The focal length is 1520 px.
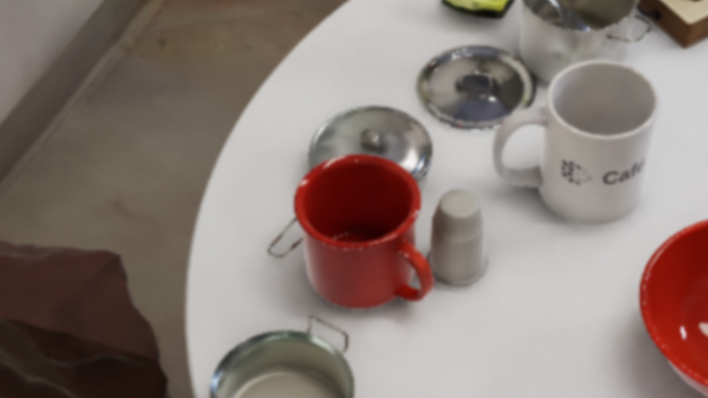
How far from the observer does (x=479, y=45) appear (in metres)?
1.32

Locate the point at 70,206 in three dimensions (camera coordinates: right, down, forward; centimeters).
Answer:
(-41.0, 1.1, 219.1)

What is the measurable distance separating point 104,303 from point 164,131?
678mm

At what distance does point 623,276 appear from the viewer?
1.15 meters

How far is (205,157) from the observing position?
224.7 cm

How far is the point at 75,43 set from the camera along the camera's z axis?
229.0cm

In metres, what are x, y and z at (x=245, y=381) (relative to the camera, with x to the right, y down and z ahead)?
(-0.078, 0.131, 1.089)

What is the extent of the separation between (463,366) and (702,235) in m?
0.20

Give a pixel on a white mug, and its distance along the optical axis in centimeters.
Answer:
(606, 148), 111.4 centimeters

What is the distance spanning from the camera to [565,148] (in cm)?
113.1

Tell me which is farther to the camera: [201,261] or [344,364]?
[201,261]

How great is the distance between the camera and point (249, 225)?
1191mm

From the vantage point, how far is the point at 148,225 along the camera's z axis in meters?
2.16

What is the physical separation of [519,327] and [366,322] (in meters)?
0.11

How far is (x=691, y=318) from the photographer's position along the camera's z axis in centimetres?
110.7

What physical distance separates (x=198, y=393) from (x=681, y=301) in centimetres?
35.4

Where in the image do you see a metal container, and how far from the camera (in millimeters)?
(264, 390), 1086 millimeters
